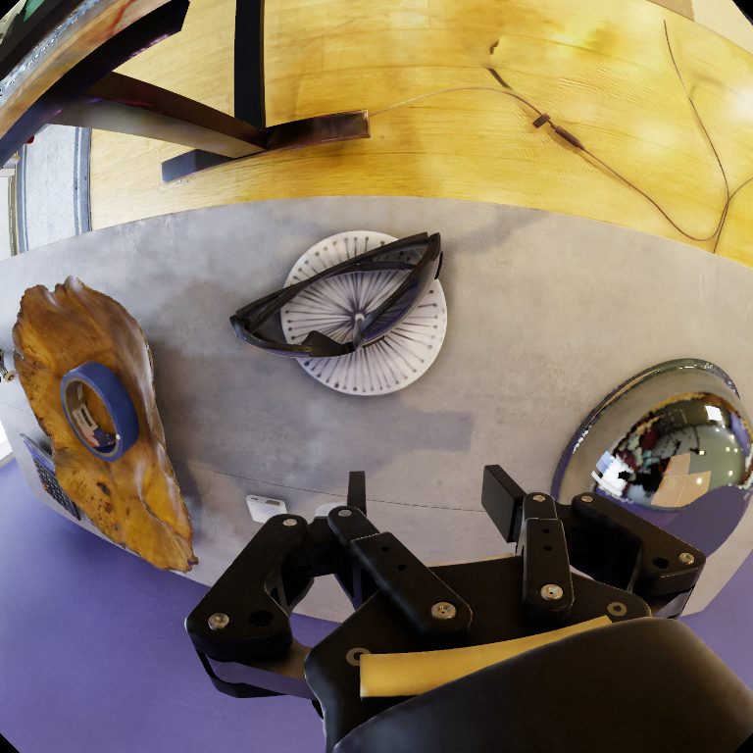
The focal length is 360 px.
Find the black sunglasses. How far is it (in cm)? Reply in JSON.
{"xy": [403, 306], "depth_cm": 17.6}
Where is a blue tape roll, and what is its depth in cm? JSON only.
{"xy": [69, 389], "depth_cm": 25.1}
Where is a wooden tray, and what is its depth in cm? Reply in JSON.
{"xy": [133, 507], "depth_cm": 31.1}
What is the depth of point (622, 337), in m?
0.195
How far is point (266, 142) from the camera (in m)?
0.738
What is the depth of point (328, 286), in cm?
20.8
